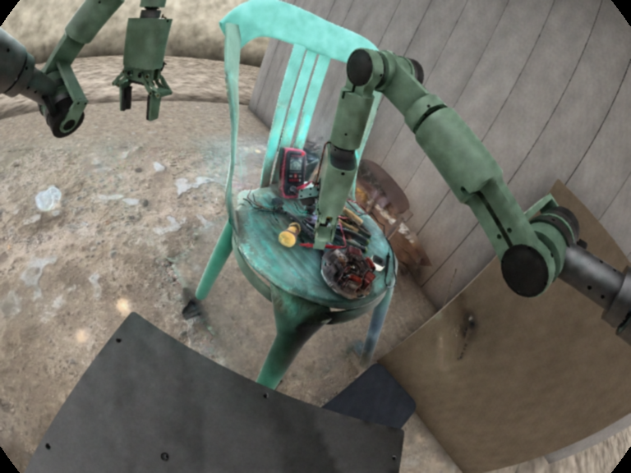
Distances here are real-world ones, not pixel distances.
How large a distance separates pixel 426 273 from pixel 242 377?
1115 mm

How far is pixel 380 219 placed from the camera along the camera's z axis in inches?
53.56

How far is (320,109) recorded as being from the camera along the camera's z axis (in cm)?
165.9

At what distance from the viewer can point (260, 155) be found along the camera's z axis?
1762 mm

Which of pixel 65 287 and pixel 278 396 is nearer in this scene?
pixel 278 396

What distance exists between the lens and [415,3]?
937 mm

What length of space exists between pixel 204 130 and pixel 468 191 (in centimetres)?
198.2

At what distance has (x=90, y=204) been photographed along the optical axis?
2.865ft

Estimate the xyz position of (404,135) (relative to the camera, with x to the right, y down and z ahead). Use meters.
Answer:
(0.457, -0.516, 1.217)

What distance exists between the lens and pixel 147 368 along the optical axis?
0.998 ft

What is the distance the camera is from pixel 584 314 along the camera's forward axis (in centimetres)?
34.9

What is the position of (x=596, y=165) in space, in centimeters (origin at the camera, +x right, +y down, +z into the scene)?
(104.8, -26.5, 53.4)

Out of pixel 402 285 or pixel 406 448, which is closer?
pixel 406 448

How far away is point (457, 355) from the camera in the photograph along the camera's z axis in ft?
2.092

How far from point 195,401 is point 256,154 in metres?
1.681

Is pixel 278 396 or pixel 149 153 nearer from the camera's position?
pixel 278 396

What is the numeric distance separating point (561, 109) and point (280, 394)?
4.196ft
